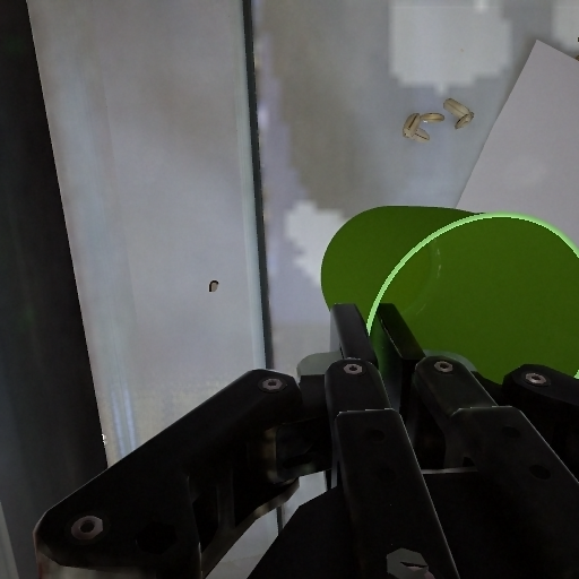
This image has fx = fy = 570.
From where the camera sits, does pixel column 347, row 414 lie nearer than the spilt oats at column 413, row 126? yes
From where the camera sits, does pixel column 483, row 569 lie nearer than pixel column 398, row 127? yes
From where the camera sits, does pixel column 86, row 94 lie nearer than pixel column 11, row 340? yes
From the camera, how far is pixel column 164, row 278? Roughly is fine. 26 cm
